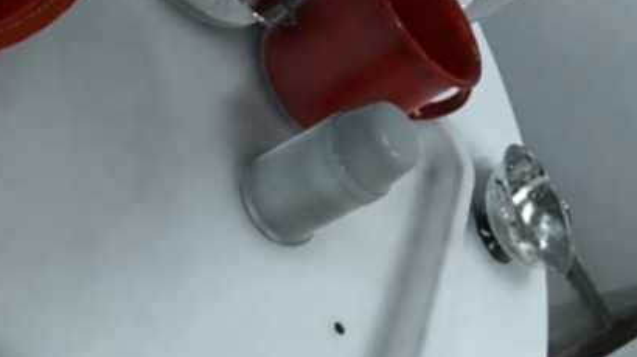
depth of the grey shaker
Report lengths in centimetres. Number only.
=> 24.0
How wide is the grey shaker where the fingers would close on it? Report lengths in centimetres. Number only.
=> 3.8
how long the grey shaker in real life
Report lengths in centimetres. Number only.
=> 7.8
